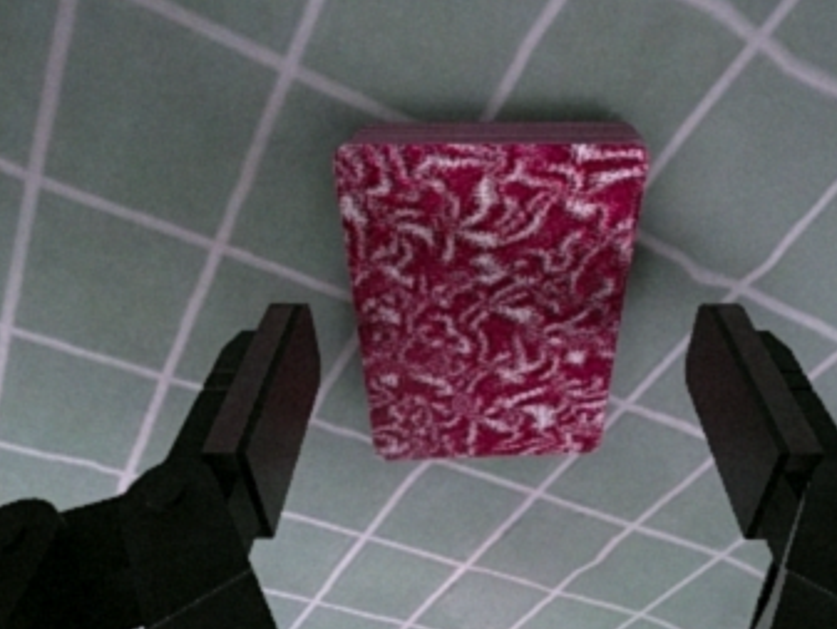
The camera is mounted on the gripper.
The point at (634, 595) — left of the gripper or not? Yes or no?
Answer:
no
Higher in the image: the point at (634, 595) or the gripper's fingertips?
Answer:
the gripper's fingertips
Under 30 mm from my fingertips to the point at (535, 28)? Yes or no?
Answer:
no
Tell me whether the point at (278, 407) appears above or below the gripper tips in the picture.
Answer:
below
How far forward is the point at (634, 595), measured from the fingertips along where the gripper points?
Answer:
24 mm
